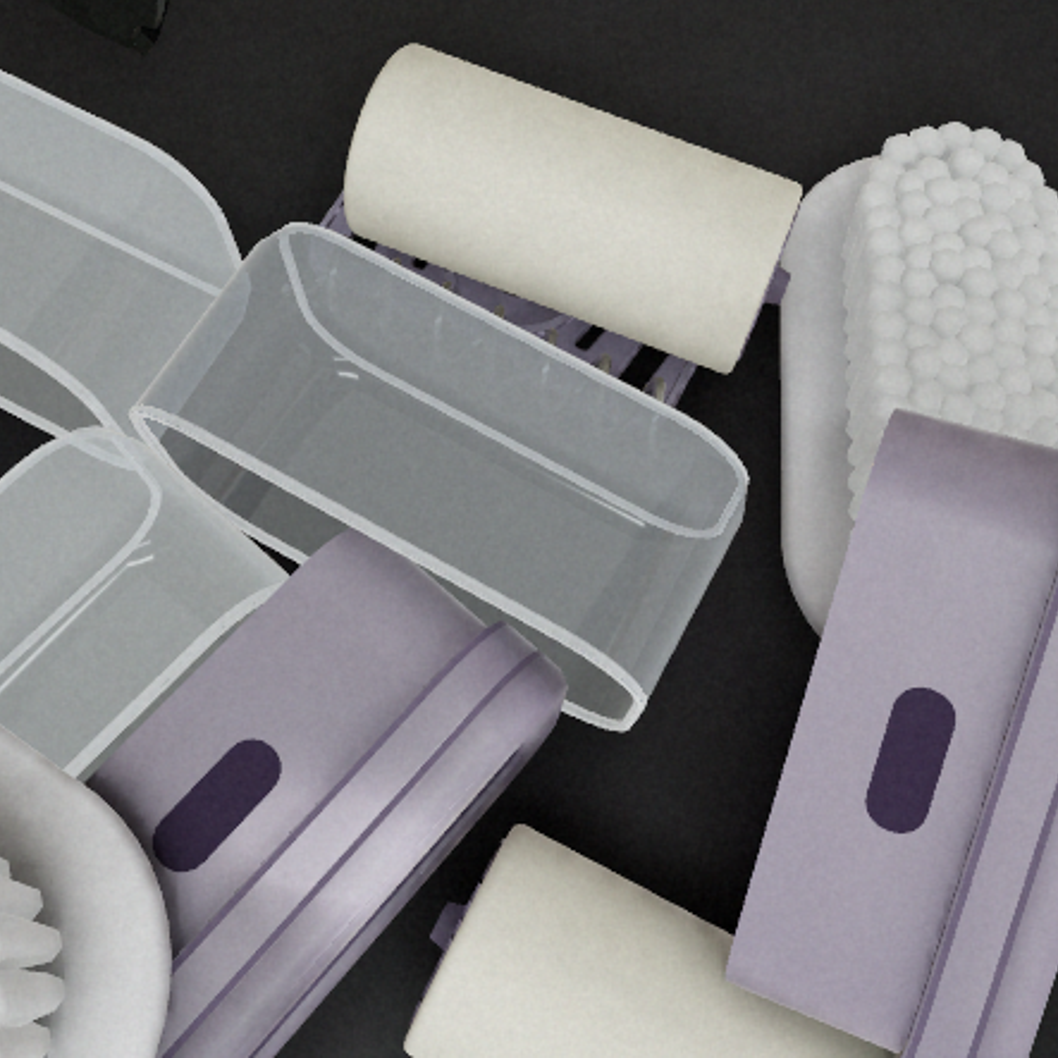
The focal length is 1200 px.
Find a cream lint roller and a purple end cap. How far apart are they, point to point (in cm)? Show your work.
Cream lint roller: at (552, 170), depth: about 16.6 cm
Purple end cap: at (963, 581), depth: about 12.3 cm
Offset across the image: about 6.9 cm
Depth offset = 16.6 - 12.3 = 4.3 cm
Total distance = sqrt(offset across the image^2 + depth offset^2) = sqrt(6.9^2 + 4.3^2) = 8.1 cm
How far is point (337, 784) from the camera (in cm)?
12.8
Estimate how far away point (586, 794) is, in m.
0.17
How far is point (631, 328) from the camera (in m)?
0.17
